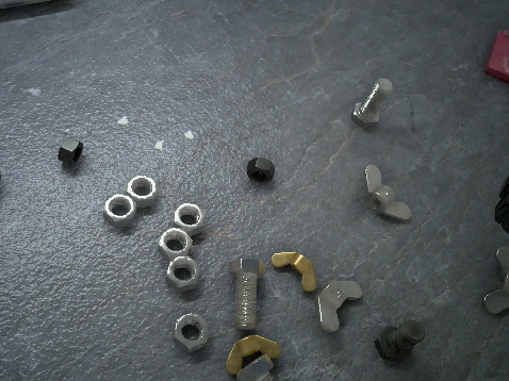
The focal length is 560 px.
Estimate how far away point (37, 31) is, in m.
0.55
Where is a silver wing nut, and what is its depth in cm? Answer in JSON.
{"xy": [343, 288], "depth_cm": 43.4}
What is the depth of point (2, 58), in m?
0.52
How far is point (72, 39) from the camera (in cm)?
54.5
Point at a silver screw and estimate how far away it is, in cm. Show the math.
Position in the image: (245, 307)
Opposite edges: (246, 258), (246, 329)
Size in the image = 329 - 258 = 71 px
Actual size ≈ 5.1 cm
Distance from the camera = focal length · actual size / size in the image = 560 · 5.1 / 71 = 40.2 cm
